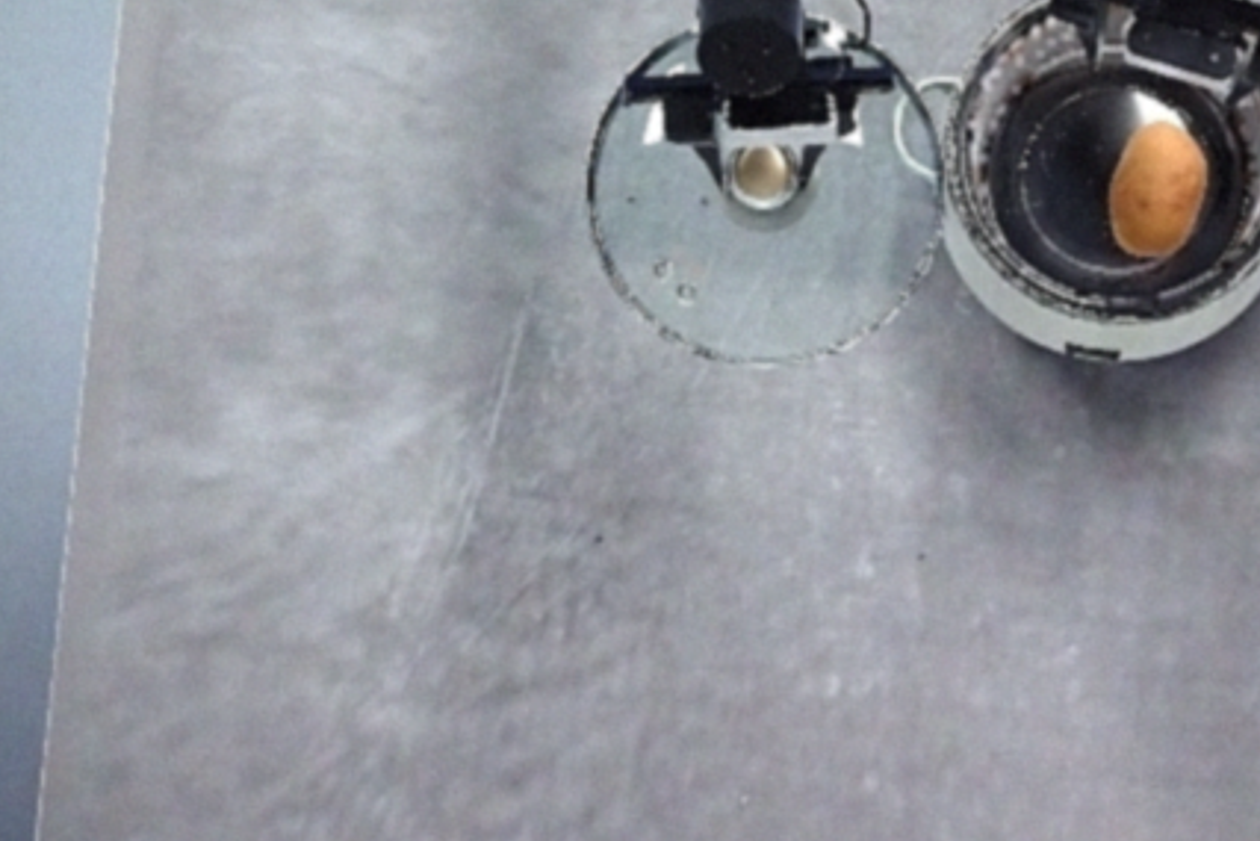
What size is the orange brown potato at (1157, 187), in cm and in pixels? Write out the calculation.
Physical size ≈ 9.4 cm
Edge pixels: (1131, 253), (1182, 126)
Size in the image = √((1182 − 1131)² + (253 − 126)²) = 137 px
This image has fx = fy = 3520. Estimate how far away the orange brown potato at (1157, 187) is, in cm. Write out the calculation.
Distance = focal length × physical size ÷ size in the image = 3520 × 9.4 ÷ 137 = 241.5 cm
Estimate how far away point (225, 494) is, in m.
2.428
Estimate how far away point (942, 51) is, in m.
2.490
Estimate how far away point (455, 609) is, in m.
2.415
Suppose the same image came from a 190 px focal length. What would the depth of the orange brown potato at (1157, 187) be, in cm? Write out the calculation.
Distance = focal length × physical size ÷ size in the image = 190 × 9.4 ÷ 137 = 13.0 cm
